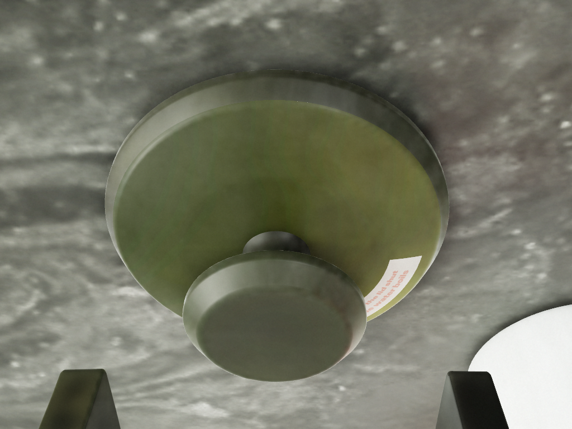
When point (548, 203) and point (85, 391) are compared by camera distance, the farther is point (548, 203).
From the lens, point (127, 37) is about 13.0 centimetres away.
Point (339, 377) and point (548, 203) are 9.3 centimetres apart.
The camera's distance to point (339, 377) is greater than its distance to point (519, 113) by 7.0 centimetres.
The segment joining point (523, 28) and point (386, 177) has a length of 4.2 centimetres.
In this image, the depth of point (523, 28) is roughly 12.8 centimetres.
